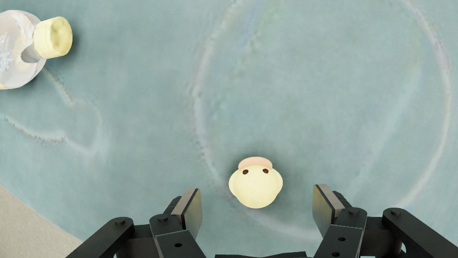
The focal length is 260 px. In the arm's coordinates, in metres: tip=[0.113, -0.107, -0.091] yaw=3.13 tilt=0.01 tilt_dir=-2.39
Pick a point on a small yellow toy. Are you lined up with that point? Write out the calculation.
Small yellow toy: at (257, 191)
Where the gripper would land: (256, 196)
Error right in the picture ~ 0.001 m
Error up in the picture ~ 0.003 m
Picture right, in the arm's axes = (cos(yaw), sin(yaw)) = (cos(3.13), sin(3.13)) = (-1.000, 0.012)
Picture up, in the arm's axes = (-sin(yaw), cos(yaw)) = (-0.012, -1.000)
Move = error right * picture right + error up * picture up = 0.001 * (-1.000, 0.012) + 0.003 * (-0.012, -1.000) = (-0.001, -0.003) m
New position = tip + move = (0.113, -0.107) + (-0.001, -0.003) = (0.112, -0.110) m
Distance to move = sqrt((-0.001)**2 + (-0.003)**2) = 0.003 m
Lined up (within 0.02 m)? 0.003 < 0.02, so yes
